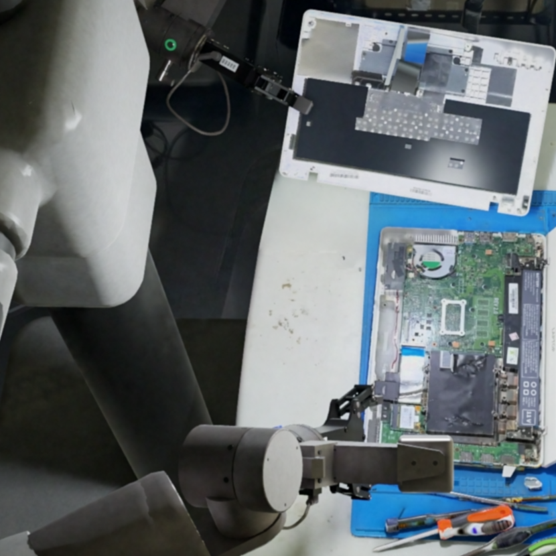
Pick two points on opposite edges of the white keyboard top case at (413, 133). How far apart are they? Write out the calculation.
True size ≈ 20.0 cm
Endpoints: (403, 196), (431, 28)
Size in pixels = √((431 - 403)² + (196 - 28)²) = 170 px
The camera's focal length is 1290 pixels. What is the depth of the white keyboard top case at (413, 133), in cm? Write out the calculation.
Depth = focal length × true size / size in pixels = 1290 × 20.0 / 170 = 151.8 cm
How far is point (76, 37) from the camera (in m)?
1.04
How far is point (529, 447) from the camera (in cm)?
142.6
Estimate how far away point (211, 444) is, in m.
1.02
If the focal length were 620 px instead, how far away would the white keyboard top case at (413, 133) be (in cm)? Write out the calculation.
Depth = focal length × true size / size in pixels = 620 × 20.0 / 170 = 72.9 cm
